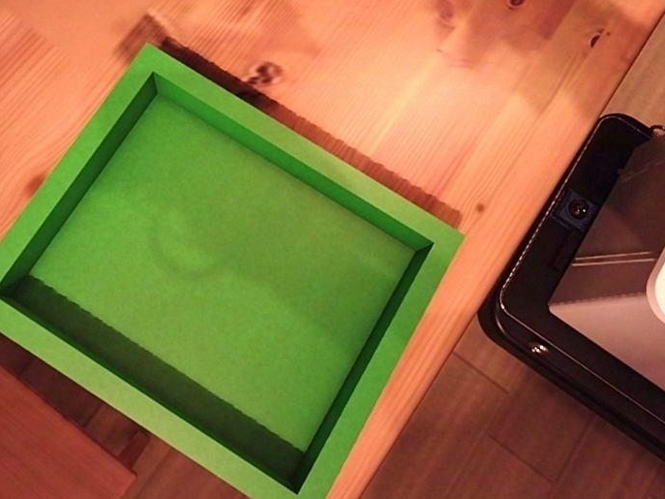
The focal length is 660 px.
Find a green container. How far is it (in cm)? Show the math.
Pixel: (287, 282)
Edge pixels: (55, 166), (386, 385)
Size in pixels = sqrt((386 - 55)^2 + (385 - 166)^2) = 397 px
Actual size: about 35.6 cm
Distance from the camera = focal length * actual size / size in pixels = 660 * 35.6 / 397 = 59.2 cm
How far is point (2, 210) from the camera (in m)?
0.655
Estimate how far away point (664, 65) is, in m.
1.585
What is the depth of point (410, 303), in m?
0.595
